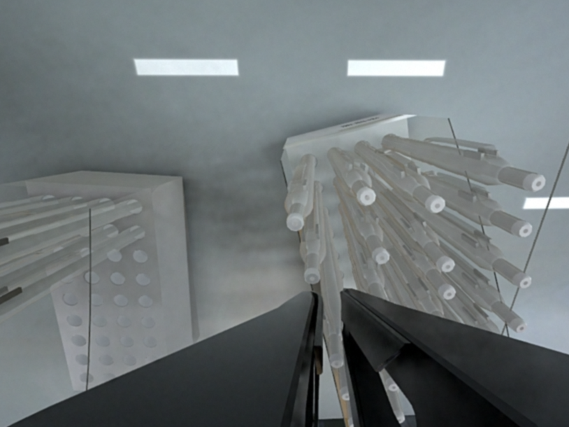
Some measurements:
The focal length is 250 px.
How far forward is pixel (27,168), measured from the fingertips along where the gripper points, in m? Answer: 0.108 meters
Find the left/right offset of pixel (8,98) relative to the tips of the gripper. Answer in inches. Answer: left 8.7 inches
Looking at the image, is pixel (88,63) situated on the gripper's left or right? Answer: left
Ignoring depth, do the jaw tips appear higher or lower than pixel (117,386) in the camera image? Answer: higher
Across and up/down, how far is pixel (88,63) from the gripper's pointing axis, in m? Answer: left 0.159 meters and up 0.123 meters
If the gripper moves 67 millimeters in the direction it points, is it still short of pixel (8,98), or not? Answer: yes
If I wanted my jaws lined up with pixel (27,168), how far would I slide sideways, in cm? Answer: left 22.7 centimeters
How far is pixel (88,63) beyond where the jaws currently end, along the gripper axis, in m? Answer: 0.094 meters
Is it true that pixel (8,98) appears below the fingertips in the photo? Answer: no
